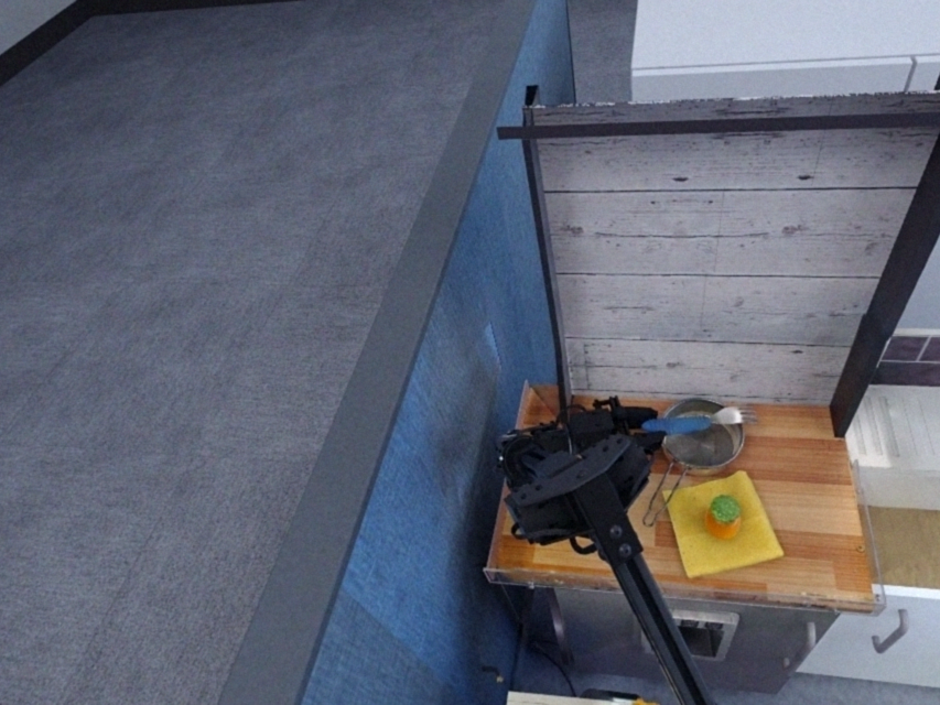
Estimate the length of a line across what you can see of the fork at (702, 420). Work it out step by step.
Actual span ≈ 12.2 cm
Endpoints: (644, 429), (744, 414)
Apparent span = √((744 − 644)² + (429 − 414)²) = 101 px
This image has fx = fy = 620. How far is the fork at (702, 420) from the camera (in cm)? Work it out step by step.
Distance = focal length × actual span / apparent span = 620 × 12.2 / 101 = 74.9 cm
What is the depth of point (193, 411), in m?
1.650
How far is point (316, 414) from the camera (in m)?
1.594
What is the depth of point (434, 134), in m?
2.380
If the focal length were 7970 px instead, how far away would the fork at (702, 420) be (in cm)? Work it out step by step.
Distance = focal length × actual span / apparent span = 7970 × 12.2 / 101 = 962.7 cm
